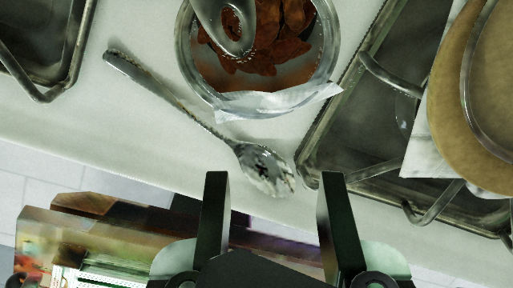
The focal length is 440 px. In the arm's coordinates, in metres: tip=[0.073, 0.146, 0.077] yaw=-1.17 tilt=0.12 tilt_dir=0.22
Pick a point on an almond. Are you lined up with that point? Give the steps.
Almond: pixel (263, 41)
Spot straight below the gripper: (262, 42)
Gap right in the image ≈ 0.000 m
Gap up in the image ≈ 0.001 m
Image right, in the arm's axes = (cos(yaw), sin(yaw)) = (cos(-1.17), sin(-1.17)) = (0.390, -0.921)
Image up, in the arm's axes = (-sin(yaw), cos(yaw)) = (0.921, 0.390)
Move = gap right × image right + gap up × image up = 0.000 × (0.390, -0.921) + 0.001 × (0.921, 0.390) = (0.001, 0.000) m
Target = tip + move = (0.073, 0.146) + (0.001, 0.000) = (0.074, 0.146) m
Distance to move = √(0.001² + 0.000²) = 0.001 m
Lined up (within 0.02 m)? 0.001 < 0.02, so yes
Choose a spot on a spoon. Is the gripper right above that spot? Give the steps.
Spoon: pixel (264, 159)
Spot straight below the gripper: (262, 42)
Gap right in the image ≈ 0.004 m
Gap up in the image ≈ -0.111 m
Image right, in the arm's axes = (cos(yaw), sin(yaw)) = (cos(-1.17), sin(-1.17)) = (0.390, -0.921)
Image up, in the arm's axes = (-sin(yaw), cos(yaw)) = (0.921, 0.390)
Move = gap right × image right + gap up × image up = 0.004 × (0.390, -0.921) + (-0.111) × (0.921, 0.390) = (-0.101, -0.047) m
Target = tip + move = (0.073, 0.146) + (-0.101, -0.047) = (-0.028, 0.099) m
Distance to move = √((-0.101)² + (-0.047)²) = 0.111 m
Lined up (within 0.02 m)? 0.111 ≥ 0.02, so no
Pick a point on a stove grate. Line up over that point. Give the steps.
Stove grate: pixel (14, 73)
Spot straight below the gripper: (262, 42)
Gap right in the image ≈ -0.149 m
Gap up in the image ≈ -0.018 m
Image right, in the arm's axes = (cos(yaw), sin(yaw)) = (cos(-1.17), sin(-1.17)) = (0.390, -0.921)
Image up, in the arm's axes = (-sin(yaw), cos(yaw)) = (0.921, 0.390)
Move = gap right × image right + gap up × image up = -0.149 × (0.390, -0.921) + (-0.018) × (0.921, 0.390) = (-0.075, 0.130) m
Target = tip + move = (0.073, 0.146) + (-0.075, 0.130) = (-0.002, 0.276) m
Distance to move = √((-0.075)² + 0.130²) = 0.150 m
Already lined up (within 0.02 m)? 0.150 ≥ 0.02, so no
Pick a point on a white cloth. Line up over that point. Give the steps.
White cloth: pixel (414, 164)
Spot straight below the gripper: (262, 42)
Gap right in the image ≈ 0.106 m
Gap up in the image ≈ -0.087 m
Image right, in the arm's axes = (cos(yaw), sin(yaw)) = (cos(-1.17), sin(-1.17)) = (0.390, -0.921)
Image up, in the arm's axes = (-sin(yaw), cos(yaw)) = (0.921, 0.390)
Move = gap right × image right + gap up × image up = 0.106 × (0.390, -0.921) + (-0.087) × (0.921, 0.390) = (-0.039, -0.132) m
Target = tip + move = (0.073, 0.146) + (-0.039, -0.132) = (0.034, 0.014) m
Distance to move = √((-0.039)² + (-0.132)²) = 0.138 m
Already lined up (within 0.02 m)? 0.138 ≥ 0.02, so no
